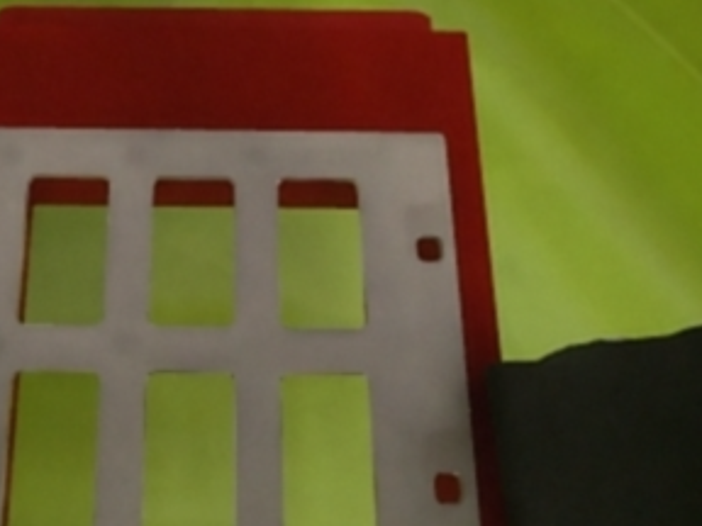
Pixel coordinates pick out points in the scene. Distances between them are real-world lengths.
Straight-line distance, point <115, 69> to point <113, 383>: 4 cm.
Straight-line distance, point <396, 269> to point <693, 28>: 13 cm.
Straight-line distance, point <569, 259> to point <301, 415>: 8 cm.
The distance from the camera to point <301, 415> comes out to 19 cm.
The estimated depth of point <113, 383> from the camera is 8 cm.
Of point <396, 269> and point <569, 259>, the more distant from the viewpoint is point <569, 259>.
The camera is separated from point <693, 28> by 19 cm.
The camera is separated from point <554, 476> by 8 cm.
